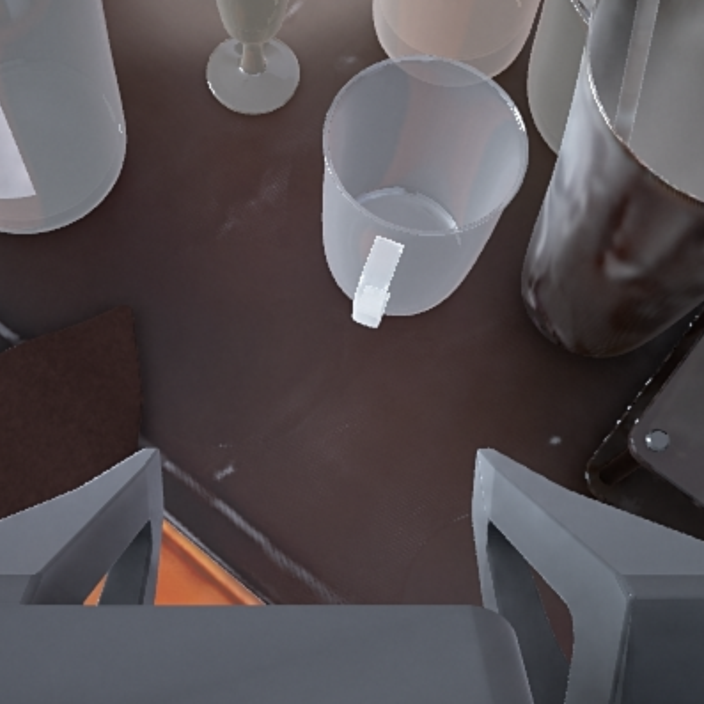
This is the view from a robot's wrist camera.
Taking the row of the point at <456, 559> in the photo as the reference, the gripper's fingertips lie above it.
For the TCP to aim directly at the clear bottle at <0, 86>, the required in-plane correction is 101 mm left and 28 mm up.
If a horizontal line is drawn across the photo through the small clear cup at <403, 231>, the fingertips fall below it.
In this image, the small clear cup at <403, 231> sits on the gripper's right.
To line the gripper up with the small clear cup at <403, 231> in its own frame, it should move 31 mm right and 16 mm down.
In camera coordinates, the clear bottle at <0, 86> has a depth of 347 mm.
